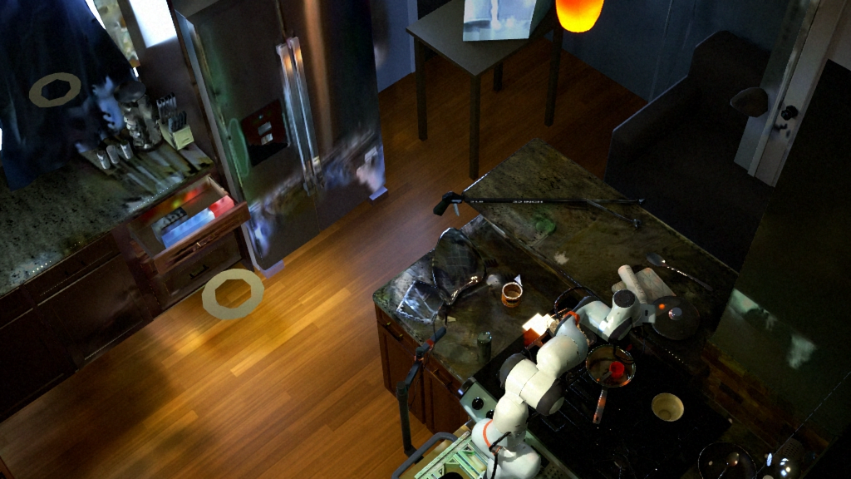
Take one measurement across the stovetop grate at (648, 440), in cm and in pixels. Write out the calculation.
Physical size ~ 22.7 cm
Edge pixels: (624, 414), (668, 461)
Apparent size = sqrt((668 - 624)**2 + (461 - 414)**2) = 64 px
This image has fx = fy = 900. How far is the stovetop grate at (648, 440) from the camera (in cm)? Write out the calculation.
Distance from the camera = focal length * physical size / apparent size = 900 * 22.7 / 64 = 319.2 cm
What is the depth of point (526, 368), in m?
2.731
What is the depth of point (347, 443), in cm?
429.8
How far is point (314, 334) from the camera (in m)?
4.689
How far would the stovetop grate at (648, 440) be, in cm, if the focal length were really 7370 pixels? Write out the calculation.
Distance from the camera = focal length * physical size / apparent size = 7370 * 22.7 / 64 = 2614.0 cm
